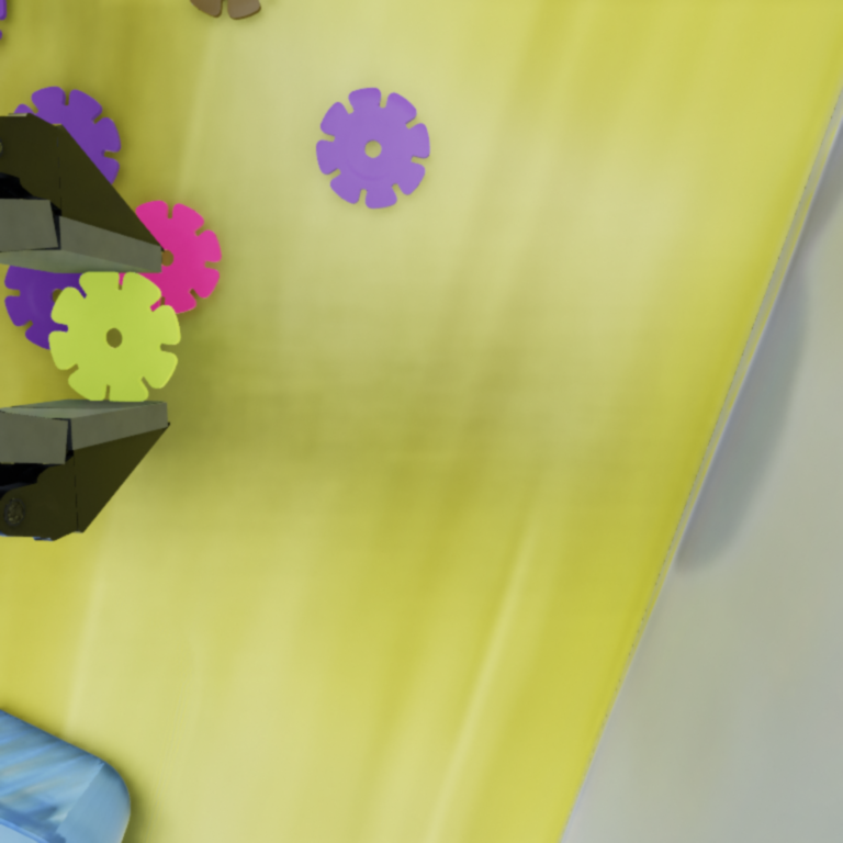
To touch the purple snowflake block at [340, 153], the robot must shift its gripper 48 mm to the right, 53 mm up and 41 mm forward.
